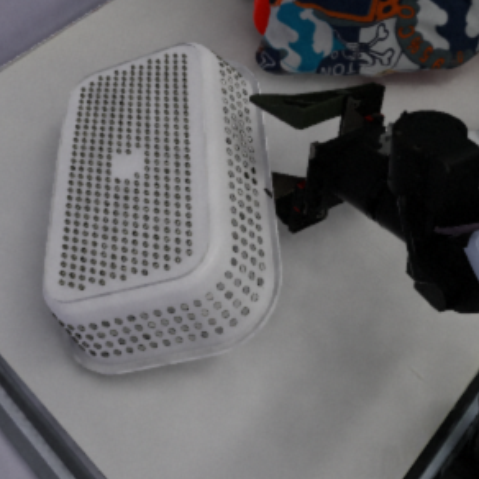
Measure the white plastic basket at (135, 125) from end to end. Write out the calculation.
True size ≈ 34.5 cm
Endpoints: (136, 57), (172, 363)
Size in the image = √((172 - 136)² + (363 - 57)²) = 308 px
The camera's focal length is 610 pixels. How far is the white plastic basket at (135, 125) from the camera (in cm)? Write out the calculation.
Distance = focal length × true size / size in the image = 610 × 34.5 / 308 = 68.3 cm
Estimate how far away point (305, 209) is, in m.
0.60
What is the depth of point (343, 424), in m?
0.59
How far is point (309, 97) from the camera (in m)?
0.60
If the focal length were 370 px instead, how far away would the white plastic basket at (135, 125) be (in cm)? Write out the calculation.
Distance = focal length × true size / size in the image = 370 × 34.5 / 308 = 41.4 cm
